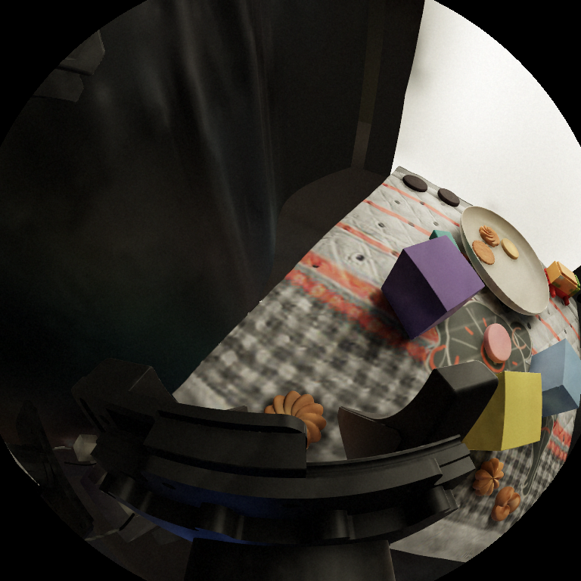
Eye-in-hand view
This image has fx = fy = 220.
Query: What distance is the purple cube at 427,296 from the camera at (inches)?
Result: 5.7 inches
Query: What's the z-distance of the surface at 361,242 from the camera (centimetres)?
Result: 23.9 centimetres
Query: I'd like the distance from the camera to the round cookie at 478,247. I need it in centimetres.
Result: 23.1 centimetres
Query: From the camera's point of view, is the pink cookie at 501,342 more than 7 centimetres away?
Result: yep
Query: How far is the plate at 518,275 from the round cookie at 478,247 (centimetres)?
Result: 9.2 centimetres
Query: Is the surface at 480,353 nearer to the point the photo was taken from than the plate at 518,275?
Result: yep
